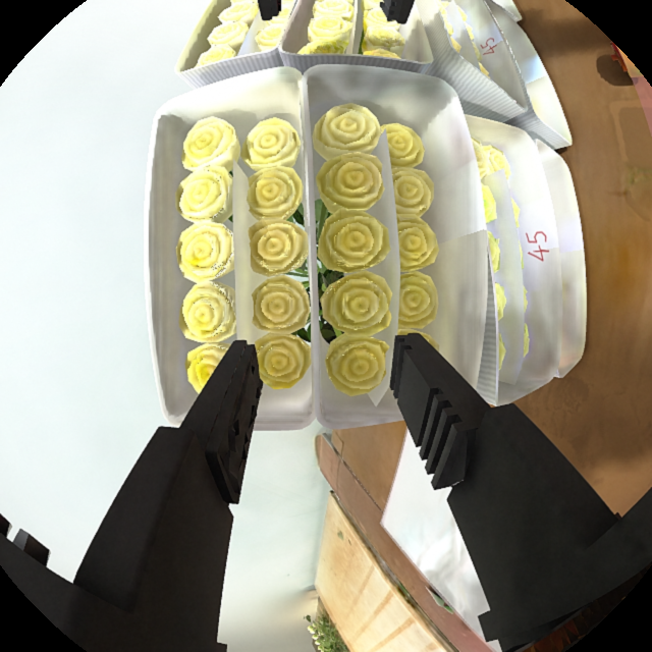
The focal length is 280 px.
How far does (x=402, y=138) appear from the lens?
0.509ft

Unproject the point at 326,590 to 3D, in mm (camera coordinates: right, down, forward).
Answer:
(2, 1189, 853)

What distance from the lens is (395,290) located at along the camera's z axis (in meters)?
0.147

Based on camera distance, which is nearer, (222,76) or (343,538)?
(222,76)

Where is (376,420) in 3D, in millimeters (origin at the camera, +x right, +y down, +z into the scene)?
(26, 49, 139)

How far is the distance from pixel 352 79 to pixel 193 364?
0.197 meters

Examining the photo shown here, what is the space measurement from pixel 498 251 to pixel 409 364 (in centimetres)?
15.6

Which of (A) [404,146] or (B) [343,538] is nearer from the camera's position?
(A) [404,146]

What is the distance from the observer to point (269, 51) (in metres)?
0.114

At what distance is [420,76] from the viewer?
10.9 centimetres

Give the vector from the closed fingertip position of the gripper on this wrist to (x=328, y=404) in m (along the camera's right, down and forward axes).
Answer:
(0.001, 0.036, 0.086)

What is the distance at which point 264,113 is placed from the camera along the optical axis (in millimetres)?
147

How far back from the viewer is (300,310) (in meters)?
0.167

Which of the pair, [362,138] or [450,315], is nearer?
[362,138]

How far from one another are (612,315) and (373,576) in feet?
2.656

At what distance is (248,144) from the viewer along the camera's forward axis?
0.149m

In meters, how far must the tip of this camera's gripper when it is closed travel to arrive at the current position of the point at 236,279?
0.090

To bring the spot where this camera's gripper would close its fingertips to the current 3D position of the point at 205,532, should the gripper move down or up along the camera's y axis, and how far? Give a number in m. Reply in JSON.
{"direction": "down", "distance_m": 0.019}

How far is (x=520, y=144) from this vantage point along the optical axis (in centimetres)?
14.9

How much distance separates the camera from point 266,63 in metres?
0.125

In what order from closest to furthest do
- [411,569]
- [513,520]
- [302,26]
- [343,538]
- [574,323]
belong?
[513,520], [302,26], [574,323], [411,569], [343,538]

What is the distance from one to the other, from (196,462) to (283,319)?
0.451 feet

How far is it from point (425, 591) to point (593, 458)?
46.6 cm

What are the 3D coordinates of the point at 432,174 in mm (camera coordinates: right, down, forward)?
(72, -102, 159)

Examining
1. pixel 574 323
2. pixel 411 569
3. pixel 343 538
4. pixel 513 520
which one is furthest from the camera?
pixel 343 538

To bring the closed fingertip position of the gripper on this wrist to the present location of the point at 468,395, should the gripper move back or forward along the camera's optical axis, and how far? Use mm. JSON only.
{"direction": "back", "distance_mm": 27}

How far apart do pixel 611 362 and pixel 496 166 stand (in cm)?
20.1
